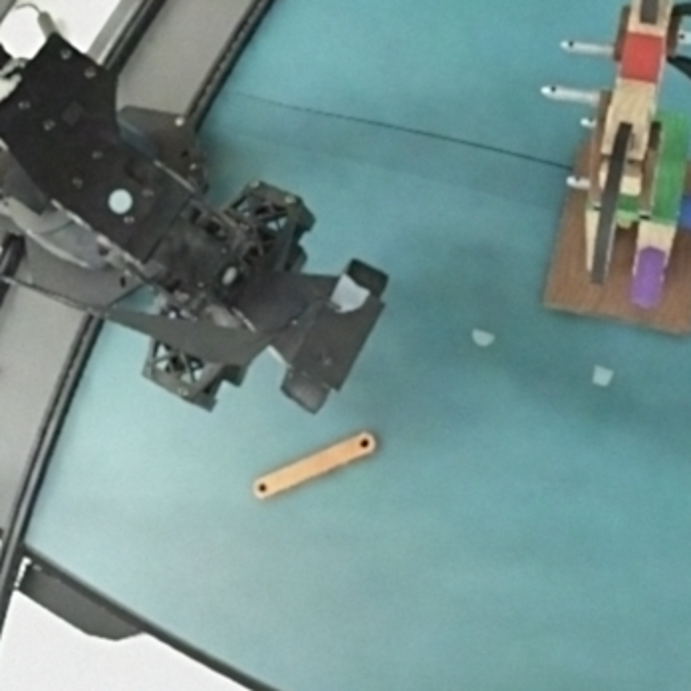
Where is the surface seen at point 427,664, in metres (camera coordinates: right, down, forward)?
(0.054, 0.231, 0.502)

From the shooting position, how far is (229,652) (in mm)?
553

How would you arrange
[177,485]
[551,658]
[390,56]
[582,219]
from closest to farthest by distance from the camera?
[551,658] < [582,219] < [177,485] < [390,56]

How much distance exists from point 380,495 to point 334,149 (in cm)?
30.4

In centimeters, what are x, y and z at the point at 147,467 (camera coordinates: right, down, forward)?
(-17.2, 10.2, 61.9)

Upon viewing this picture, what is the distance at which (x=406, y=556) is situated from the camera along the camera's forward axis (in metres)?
0.529

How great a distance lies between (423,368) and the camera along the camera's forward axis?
1.852 ft

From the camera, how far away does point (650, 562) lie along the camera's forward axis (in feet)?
1.548

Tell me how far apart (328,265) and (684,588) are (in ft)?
1.236

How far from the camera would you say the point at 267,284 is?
1.379ft

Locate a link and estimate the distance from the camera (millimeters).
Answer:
[322, 461], 563 millimeters

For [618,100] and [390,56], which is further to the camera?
[390,56]

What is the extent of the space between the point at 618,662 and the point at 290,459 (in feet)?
0.954

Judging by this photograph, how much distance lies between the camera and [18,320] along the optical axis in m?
0.724

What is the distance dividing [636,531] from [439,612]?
154 mm

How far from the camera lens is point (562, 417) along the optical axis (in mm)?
520

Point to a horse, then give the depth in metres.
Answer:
[640, 92], 0.333 metres

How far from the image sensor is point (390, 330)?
0.582 m

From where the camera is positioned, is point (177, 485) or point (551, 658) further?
point (177, 485)
